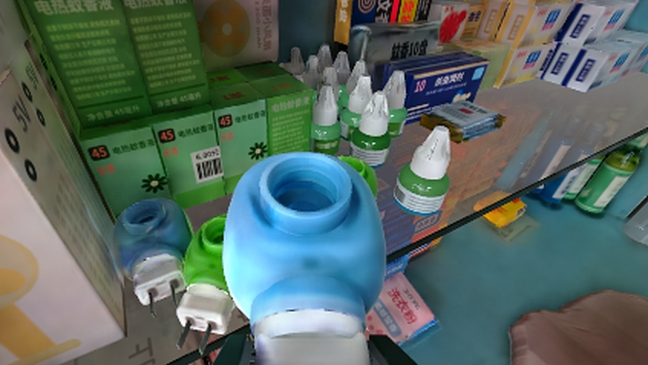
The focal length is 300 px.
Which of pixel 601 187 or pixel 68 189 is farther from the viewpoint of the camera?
pixel 601 187

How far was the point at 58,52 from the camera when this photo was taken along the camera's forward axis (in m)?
0.15

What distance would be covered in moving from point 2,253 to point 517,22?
0.61 meters

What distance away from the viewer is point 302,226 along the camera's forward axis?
0.264ft

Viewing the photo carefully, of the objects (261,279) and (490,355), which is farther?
(490,355)

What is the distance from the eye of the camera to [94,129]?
182 mm

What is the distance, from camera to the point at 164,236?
183 mm

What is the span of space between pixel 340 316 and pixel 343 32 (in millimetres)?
424

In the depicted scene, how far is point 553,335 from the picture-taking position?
48.6 centimetres

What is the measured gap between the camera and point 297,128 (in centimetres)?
28.0

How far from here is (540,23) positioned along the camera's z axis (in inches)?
19.27

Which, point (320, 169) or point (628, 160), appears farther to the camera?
point (628, 160)

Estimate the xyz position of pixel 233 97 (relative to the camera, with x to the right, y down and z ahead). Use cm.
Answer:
(-8.0, -7.1, 23.8)

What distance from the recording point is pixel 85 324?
0.14 m

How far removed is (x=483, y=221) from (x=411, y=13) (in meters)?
0.45

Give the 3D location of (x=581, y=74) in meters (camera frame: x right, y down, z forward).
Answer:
(0.387, -0.172, 0.538)

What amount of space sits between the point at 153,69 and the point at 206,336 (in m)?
0.17
